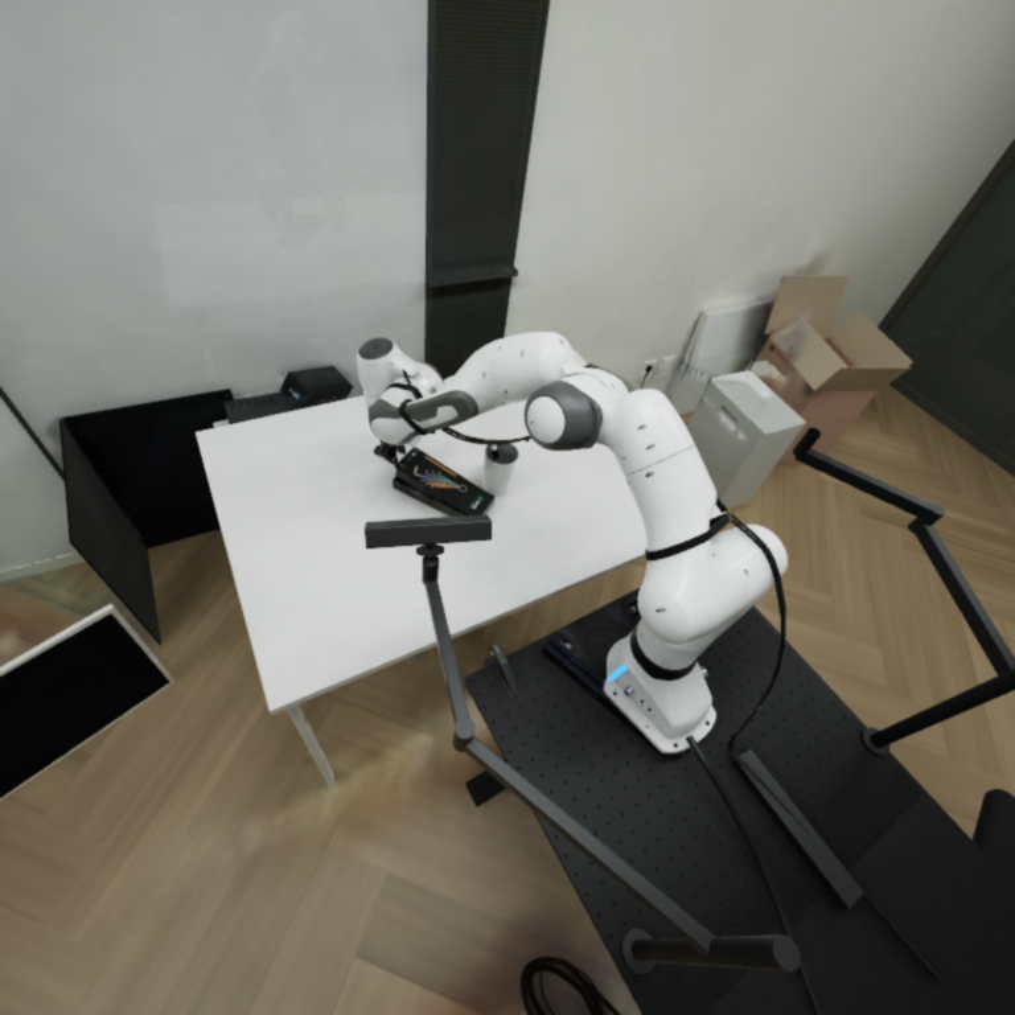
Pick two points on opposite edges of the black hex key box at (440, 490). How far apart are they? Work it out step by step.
True span ≈ 10.8 cm
Endpoints: (431, 506), (453, 470)
Span in the image = √((453 - 431)² + (506 - 470)²) = 42 px
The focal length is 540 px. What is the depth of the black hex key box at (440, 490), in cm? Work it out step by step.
Depth = focal length × true span / span in the image = 540 × 10.8 / 42 = 138.9 cm
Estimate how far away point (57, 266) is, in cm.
127.0
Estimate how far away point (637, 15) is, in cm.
143.9
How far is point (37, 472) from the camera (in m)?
1.618
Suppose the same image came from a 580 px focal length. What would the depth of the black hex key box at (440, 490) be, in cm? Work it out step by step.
Depth = focal length × true span / span in the image = 580 × 10.8 / 42 = 149.1 cm
